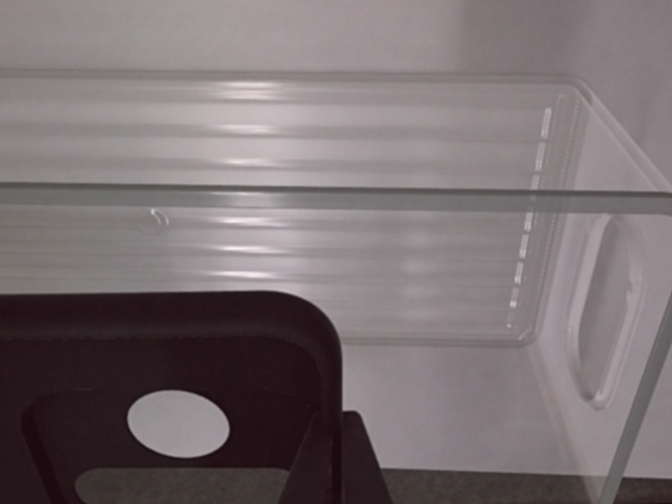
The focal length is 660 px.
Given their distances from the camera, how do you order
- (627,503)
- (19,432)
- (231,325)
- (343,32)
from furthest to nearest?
(627,503), (343,32), (19,432), (231,325)

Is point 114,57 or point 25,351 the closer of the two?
point 25,351

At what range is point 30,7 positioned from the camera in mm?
171

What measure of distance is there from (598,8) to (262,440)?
0.132 m

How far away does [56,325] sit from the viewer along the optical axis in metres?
0.106

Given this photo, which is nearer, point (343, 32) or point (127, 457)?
point (127, 457)

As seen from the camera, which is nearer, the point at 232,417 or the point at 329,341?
the point at 329,341

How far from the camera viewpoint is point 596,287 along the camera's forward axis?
213 millimetres

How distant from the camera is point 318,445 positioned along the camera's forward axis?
114 millimetres

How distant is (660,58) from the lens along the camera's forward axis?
0.171 metres

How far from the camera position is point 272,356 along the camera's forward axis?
12.1 centimetres

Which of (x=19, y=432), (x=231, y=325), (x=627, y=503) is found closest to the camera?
(x=231, y=325)

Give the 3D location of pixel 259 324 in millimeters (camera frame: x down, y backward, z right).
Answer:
(12, -106, -12)

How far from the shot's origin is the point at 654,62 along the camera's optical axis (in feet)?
0.564

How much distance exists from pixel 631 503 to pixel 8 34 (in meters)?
1.364

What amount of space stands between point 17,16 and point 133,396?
0.107m

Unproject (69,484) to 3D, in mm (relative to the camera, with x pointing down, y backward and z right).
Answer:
(52, -147, -59)

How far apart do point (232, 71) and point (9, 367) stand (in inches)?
3.73

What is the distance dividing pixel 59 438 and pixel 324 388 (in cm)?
6.3

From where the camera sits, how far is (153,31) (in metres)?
0.173

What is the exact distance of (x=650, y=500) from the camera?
1.242 m

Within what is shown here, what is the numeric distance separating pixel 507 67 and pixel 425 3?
2.8 cm

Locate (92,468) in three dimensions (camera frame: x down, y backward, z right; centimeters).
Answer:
(4.7, -14.4, -5.3)
